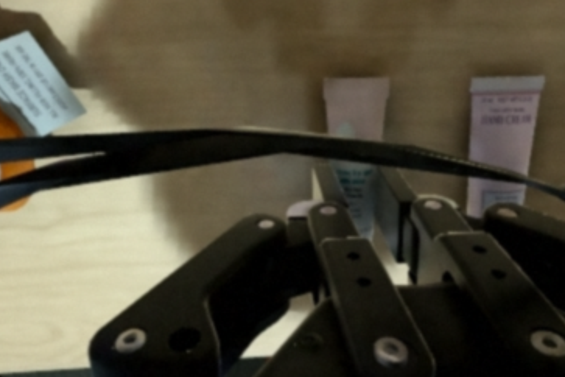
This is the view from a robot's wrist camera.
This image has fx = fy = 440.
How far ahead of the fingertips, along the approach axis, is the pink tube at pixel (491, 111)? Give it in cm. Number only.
0.5
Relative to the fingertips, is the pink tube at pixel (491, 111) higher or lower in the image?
Higher.
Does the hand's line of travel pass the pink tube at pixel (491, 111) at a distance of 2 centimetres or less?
No.
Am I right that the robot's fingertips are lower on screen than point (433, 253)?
No.
